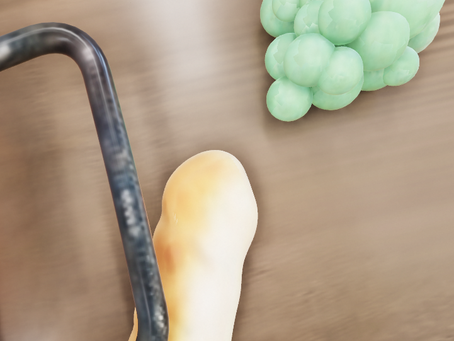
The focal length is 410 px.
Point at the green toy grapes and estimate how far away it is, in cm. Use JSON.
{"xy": [365, 24], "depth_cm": 12.3}
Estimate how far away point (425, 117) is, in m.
0.15
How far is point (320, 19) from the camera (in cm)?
12.6
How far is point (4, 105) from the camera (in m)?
0.15
